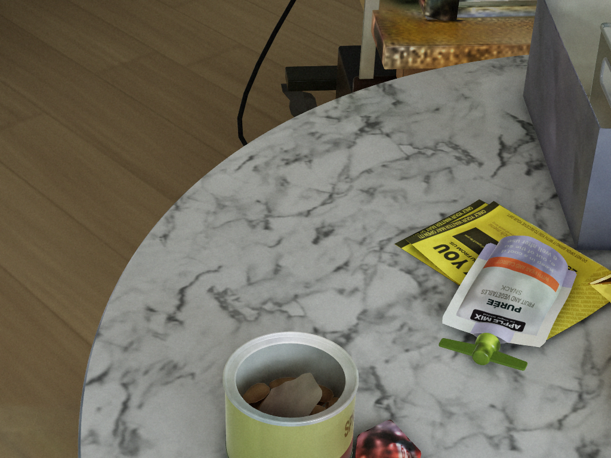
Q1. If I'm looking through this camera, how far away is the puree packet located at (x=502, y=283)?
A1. Around 0.869 metres

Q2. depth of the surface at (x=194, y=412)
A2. Around 0.778 metres

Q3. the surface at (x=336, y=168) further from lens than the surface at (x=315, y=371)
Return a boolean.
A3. True

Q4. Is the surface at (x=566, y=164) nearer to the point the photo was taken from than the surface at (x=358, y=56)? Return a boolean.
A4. True

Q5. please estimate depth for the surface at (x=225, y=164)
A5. Around 1.041 metres

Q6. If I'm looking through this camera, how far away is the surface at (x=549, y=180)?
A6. Around 1.030 metres

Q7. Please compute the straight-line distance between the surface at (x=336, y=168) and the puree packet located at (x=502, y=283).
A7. Around 0.231 metres

